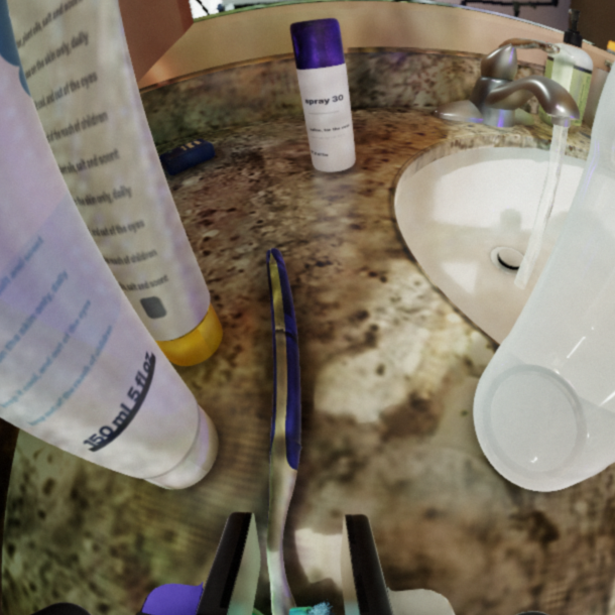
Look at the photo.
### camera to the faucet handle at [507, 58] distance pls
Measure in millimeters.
approx. 246 mm

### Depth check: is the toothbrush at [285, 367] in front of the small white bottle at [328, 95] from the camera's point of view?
yes

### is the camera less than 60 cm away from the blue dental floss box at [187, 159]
yes

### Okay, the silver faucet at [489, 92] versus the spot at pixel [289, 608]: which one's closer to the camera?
the spot at pixel [289, 608]

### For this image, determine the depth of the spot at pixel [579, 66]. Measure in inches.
approx. 9.2 in

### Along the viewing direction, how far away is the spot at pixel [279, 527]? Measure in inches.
approx. 3.5 in

